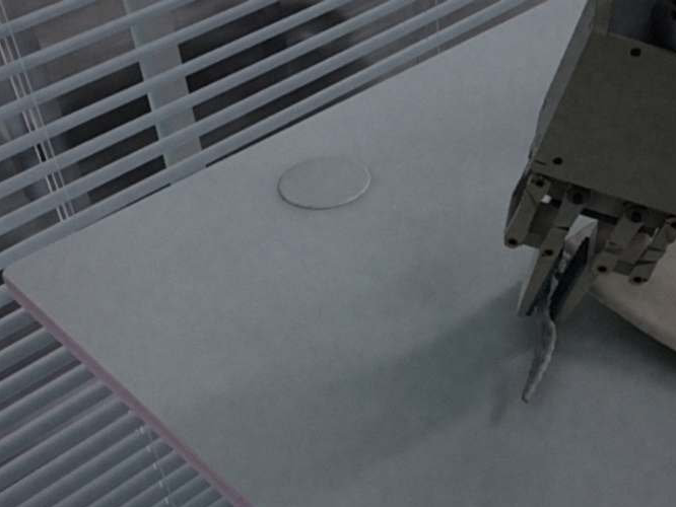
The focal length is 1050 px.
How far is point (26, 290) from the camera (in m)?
0.63
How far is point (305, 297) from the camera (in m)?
0.61
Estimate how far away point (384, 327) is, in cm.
59.1
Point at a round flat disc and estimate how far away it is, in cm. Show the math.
Location: (314, 186)
Edges: (278, 183), (369, 183)
Size in pixels = 369 - 278 = 91 px
Actual size: about 6.2 cm
Depth = focal length * actual size / size in pixels = 1050 * 6.2 / 91 = 71.5 cm
